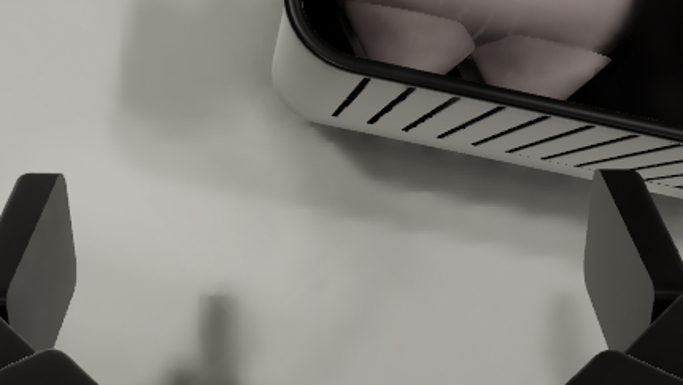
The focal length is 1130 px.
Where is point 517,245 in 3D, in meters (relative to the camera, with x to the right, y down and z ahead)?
(0.052, 0.016, 0.341)

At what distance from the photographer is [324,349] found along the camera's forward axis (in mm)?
331

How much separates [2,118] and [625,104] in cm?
17.5

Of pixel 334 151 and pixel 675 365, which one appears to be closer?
pixel 675 365

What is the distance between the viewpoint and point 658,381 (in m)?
0.125

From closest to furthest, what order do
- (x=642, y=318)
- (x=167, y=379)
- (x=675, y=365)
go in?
(x=675, y=365) → (x=642, y=318) → (x=167, y=379)

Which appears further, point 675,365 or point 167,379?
point 167,379

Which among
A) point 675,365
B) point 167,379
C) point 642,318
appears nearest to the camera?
point 675,365

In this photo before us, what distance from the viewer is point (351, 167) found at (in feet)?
1.105

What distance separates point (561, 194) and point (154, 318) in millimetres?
126

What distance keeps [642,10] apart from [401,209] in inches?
3.76

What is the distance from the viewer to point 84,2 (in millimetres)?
332

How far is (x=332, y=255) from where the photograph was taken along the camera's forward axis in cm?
33.4

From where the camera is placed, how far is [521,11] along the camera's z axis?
25.7cm

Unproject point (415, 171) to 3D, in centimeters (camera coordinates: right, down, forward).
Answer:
(2.2, -0.6, 33.9)

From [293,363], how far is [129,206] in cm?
6.6

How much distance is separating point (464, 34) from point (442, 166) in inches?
3.13

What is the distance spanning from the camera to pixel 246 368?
0.328 m

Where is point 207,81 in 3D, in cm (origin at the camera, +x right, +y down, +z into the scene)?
(-4.0, -3.3, 33.4)

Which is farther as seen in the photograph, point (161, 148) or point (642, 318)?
point (161, 148)

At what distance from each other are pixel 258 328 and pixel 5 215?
0.544 ft

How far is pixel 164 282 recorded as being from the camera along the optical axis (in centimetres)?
32.8

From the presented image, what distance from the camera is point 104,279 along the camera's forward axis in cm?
32.6
